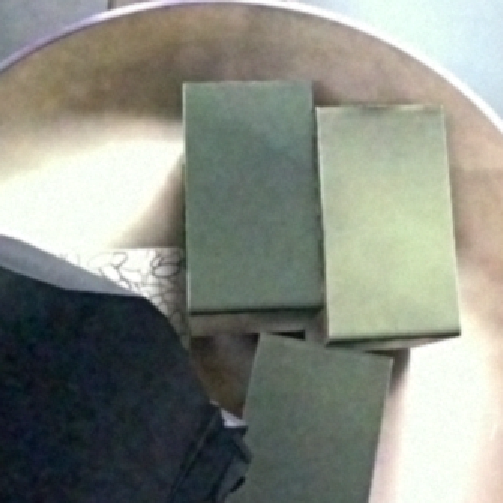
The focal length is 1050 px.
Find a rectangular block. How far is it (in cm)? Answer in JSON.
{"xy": [415, 281], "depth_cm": 16.0}
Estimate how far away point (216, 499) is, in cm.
11.2
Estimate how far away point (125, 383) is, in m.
0.066
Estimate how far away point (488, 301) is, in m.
0.197
